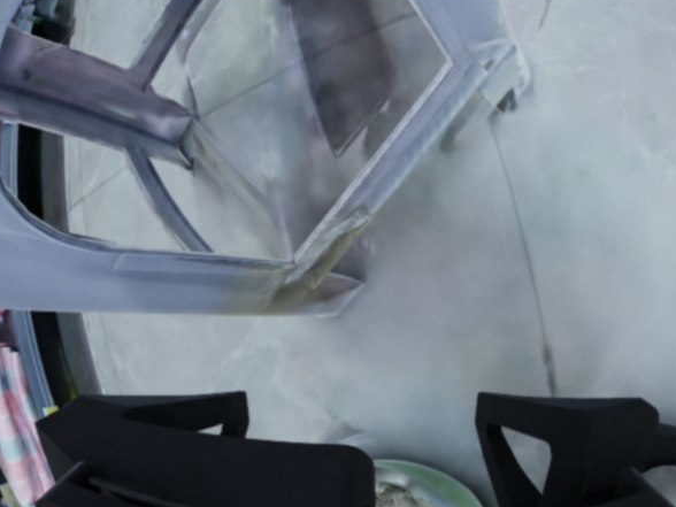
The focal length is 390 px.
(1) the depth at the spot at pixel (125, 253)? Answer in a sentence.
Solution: It's about 17.1 centimetres away.
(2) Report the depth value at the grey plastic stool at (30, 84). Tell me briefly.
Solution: Looks like 30.2 centimetres.
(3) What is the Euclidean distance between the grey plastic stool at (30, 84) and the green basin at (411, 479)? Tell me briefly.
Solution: Best guess: 58.9 centimetres.
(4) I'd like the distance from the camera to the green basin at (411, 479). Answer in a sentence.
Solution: It's 35.1 centimetres away.
